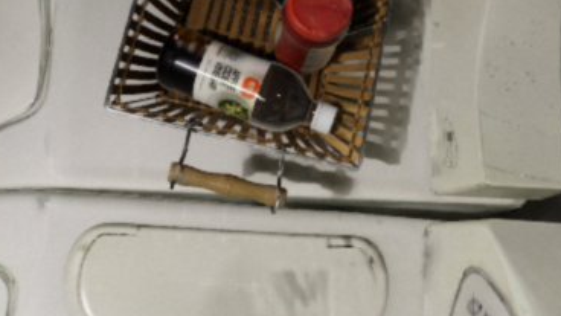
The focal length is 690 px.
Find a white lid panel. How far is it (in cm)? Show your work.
Position in the image: (159, 296)
Endpoints: (64, 284), (387, 302)
Apparent span = √((387 − 64)² + (302 − 284)²) = 324 px
Real span ≈ 33.5 cm
Depth = focal length × real span / apparent span = 690 × 33.5 / 324 = 71.3 cm
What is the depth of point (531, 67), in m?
0.771
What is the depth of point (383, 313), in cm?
75.4
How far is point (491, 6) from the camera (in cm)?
76.3
